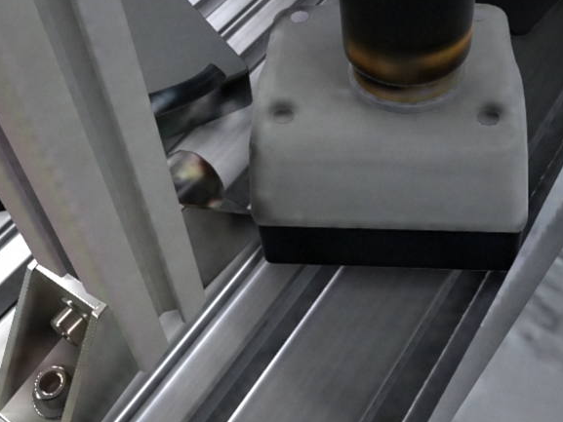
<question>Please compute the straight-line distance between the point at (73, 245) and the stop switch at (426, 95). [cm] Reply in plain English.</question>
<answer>Just about 9.9 cm.</answer>
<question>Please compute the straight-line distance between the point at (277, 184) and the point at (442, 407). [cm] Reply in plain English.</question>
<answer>Just about 7.3 cm.</answer>
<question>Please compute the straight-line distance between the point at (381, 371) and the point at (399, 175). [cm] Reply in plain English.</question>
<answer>Just about 5.5 cm.</answer>
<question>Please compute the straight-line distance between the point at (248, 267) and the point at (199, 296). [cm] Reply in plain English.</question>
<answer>Just about 2.1 cm.</answer>
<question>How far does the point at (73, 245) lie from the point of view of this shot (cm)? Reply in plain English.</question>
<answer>16.4 cm, roughly.</answer>
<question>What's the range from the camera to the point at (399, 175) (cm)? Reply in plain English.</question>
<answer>The point at (399, 175) sits about 19.4 cm away.</answer>
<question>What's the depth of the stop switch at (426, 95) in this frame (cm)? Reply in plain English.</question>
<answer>19.2 cm or so.</answer>
